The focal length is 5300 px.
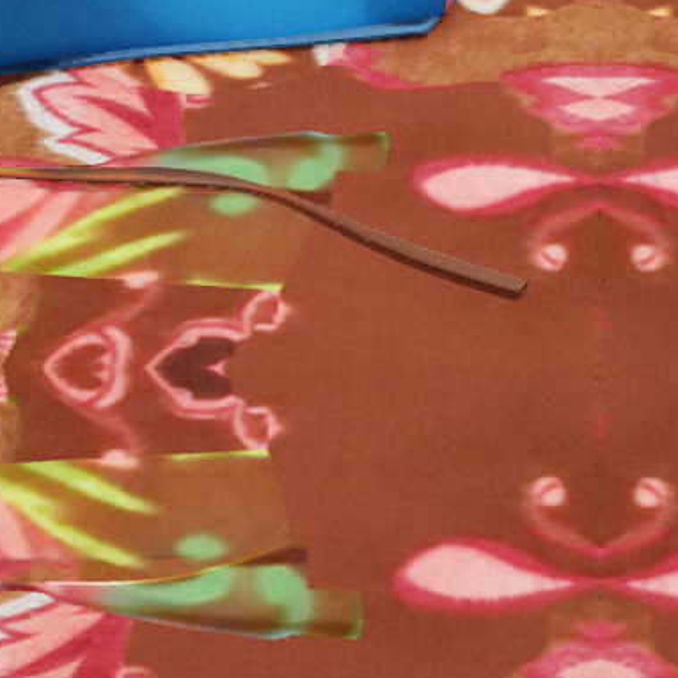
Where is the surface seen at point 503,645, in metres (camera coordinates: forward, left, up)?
(2.103, -0.065, -0.121)

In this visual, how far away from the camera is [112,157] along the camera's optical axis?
2.387 metres

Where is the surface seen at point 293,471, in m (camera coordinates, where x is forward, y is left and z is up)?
(2.197, 0.019, -0.055)

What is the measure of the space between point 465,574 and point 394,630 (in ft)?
0.150

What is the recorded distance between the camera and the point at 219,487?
218.9cm

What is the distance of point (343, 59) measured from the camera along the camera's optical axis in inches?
96.39

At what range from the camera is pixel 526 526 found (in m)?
2.165

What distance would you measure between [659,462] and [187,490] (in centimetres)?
19.6

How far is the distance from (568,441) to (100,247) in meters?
0.248

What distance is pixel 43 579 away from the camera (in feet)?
7.027

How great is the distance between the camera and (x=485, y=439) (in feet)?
7.258

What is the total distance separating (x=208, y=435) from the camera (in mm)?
2218

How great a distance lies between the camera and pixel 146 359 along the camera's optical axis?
89.05 inches

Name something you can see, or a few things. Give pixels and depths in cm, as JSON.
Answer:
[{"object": "brown strap", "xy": [61, 173], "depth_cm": 237.2}]

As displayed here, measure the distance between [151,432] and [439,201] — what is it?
20.7 centimetres
